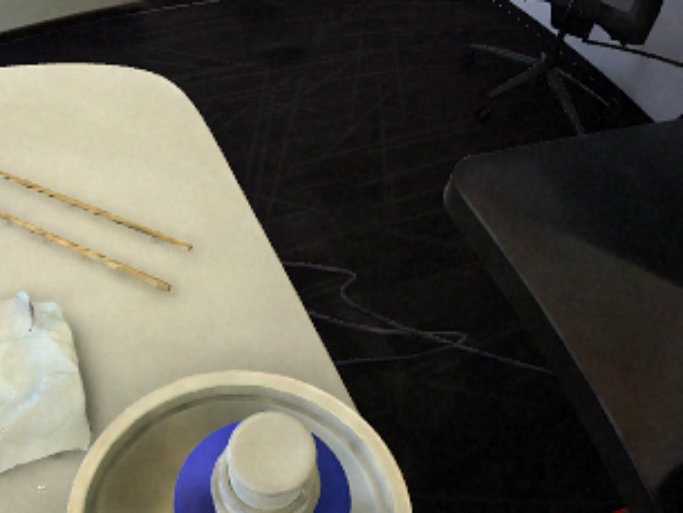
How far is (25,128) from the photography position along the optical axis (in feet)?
1.304

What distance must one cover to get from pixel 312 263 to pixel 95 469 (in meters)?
1.101

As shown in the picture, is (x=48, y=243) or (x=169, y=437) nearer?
(x=169, y=437)

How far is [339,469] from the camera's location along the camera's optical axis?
0.136m

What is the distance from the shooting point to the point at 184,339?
30.5cm

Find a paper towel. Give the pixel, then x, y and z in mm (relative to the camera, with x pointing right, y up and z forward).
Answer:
(10, 364), at (-205, -69, 263)

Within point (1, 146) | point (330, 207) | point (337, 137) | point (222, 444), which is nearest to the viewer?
point (222, 444)

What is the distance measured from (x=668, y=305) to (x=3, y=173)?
469 mm

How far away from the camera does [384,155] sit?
1.592 meters

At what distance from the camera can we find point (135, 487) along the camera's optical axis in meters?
0.222

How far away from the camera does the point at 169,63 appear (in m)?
1.750

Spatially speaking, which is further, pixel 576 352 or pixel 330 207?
pixel 330 207

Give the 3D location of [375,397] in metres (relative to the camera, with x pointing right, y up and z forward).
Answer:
(0.080, -0.312, 1.100)

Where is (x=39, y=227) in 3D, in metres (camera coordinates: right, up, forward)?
(-0.228, 0.022, 0.335)

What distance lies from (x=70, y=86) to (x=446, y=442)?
0.994 m

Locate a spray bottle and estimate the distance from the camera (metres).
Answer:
(265, 498), 0.085 metres

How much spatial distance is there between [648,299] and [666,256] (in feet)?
0.119

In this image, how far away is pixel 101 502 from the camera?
19.4cm

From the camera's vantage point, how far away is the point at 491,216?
21.0 centimetres
